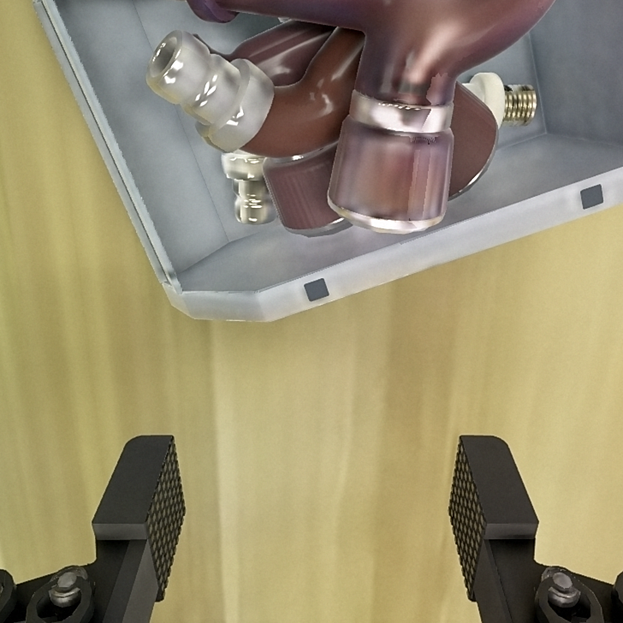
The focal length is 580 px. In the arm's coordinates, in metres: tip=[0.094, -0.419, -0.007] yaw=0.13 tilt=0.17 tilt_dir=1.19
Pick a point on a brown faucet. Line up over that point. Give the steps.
Brown faucet: at (252, 125)
Where the gripper would land: (294, 306)
Error right in the picture ≈ -0.011 m
Error up in the picture ≈ 0.054 m
Picture right, in the arm's axes = (cos(yaw), sin(yaw)) = (cos(0.13), sin(0.13)) = (0.992, 0.130)
Picture up, in the arm's axes = (-sin(yaw), cos(yaw)) = (-0.130, 0.992)
Move = error right * picture right + error up * picture up = -0.011 * (0.992, 0.130) + 0.054 * (-0.130, 0.992) = (-0.018, 0.052) m
New position = tip + move = (0.094, -0.419) + (-0.018, 0.052) = (0.076, -0.367) m
Length of the move = sqrt((-0.018)^2 + 0.052^2) = 0.055 m
Lined up already (within 0.02 m)? 0.055 >= 0.02, so no
